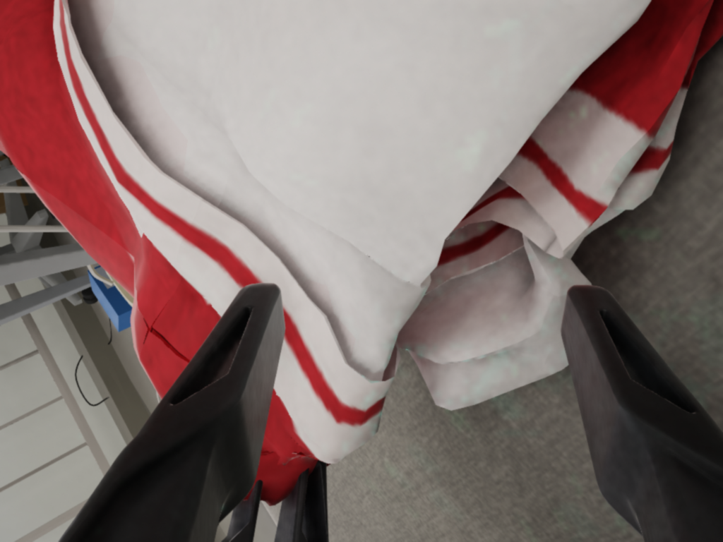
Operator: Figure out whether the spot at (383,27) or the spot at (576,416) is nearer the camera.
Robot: The spot at (383,27).
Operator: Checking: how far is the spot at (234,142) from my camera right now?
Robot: 11.4 centimetres.
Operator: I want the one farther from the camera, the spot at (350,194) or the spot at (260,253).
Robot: The spot at (260,253).
